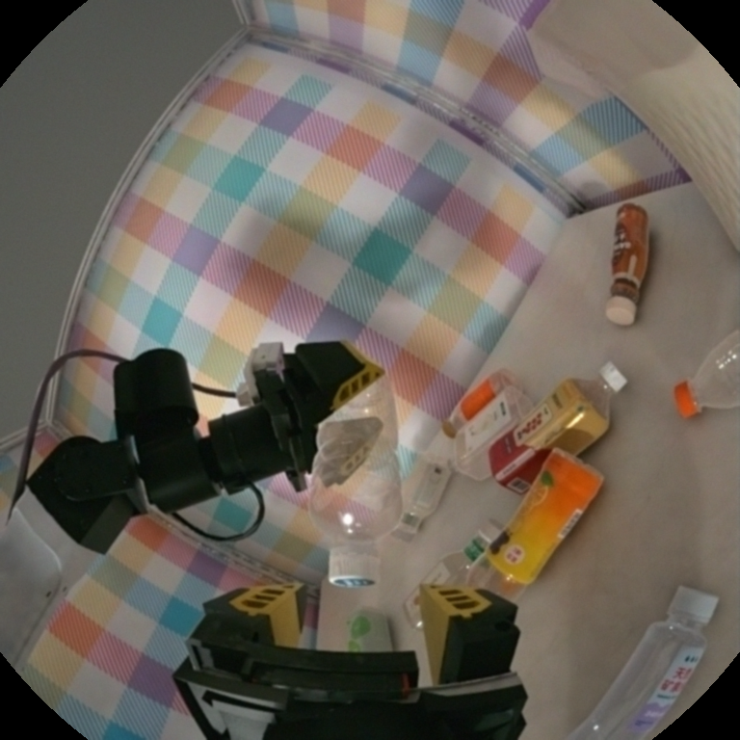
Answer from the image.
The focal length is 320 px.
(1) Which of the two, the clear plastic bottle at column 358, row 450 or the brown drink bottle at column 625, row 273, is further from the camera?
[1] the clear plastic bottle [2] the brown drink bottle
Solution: [2]
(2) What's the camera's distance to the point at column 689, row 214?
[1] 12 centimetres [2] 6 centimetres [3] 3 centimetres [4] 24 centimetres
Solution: [4]
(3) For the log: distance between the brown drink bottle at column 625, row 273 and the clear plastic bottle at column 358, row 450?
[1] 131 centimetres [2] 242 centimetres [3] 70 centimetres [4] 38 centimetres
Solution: [4]
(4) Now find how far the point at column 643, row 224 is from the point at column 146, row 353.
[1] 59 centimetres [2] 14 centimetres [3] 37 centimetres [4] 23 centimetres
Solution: [1]
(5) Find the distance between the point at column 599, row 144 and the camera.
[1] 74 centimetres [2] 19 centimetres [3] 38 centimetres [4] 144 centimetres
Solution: [3]
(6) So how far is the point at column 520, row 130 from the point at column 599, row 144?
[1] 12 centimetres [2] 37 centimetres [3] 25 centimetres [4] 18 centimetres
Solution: [4]
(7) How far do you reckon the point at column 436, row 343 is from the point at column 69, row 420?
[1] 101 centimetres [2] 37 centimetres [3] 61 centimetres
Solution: [1]
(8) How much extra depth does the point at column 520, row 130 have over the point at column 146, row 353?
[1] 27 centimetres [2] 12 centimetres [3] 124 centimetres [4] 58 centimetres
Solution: [1]
